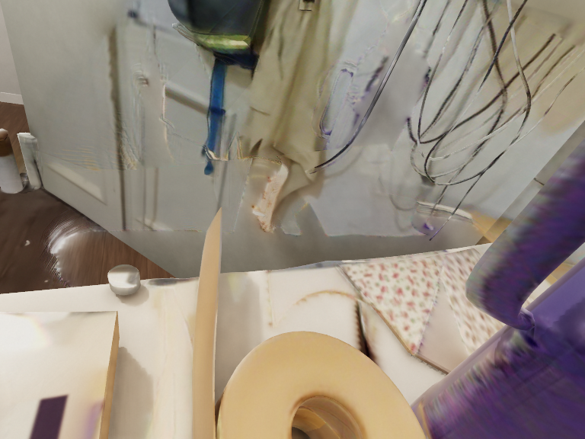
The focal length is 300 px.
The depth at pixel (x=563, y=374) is 122 mm.
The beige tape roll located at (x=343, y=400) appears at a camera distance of 177 mm.
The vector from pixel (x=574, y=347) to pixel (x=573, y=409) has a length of 24 mm.
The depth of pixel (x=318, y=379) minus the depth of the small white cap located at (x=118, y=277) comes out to -62 mm.
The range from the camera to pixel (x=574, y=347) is 120 mm.
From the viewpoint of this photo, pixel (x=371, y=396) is 183 mm away.
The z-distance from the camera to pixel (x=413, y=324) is 312 mm.
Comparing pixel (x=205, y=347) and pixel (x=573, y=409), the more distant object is pixel (x=205, y=347).
